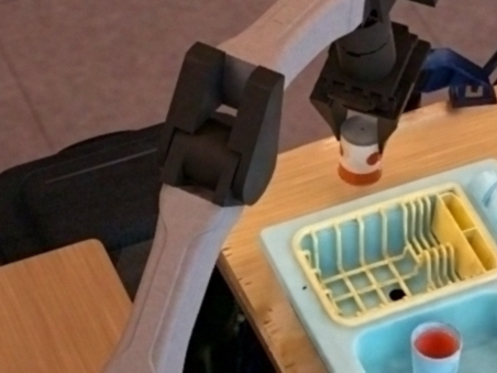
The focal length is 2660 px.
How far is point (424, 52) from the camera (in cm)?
269.1
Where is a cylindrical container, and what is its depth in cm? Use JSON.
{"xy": [354, 172], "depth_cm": 273.2}
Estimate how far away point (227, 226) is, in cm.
238.1
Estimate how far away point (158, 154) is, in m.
2.37
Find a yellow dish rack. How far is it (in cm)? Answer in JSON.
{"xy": [474, 247], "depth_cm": 263.5}
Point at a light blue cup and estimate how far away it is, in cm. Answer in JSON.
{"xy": [451, 362], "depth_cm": 250.8}
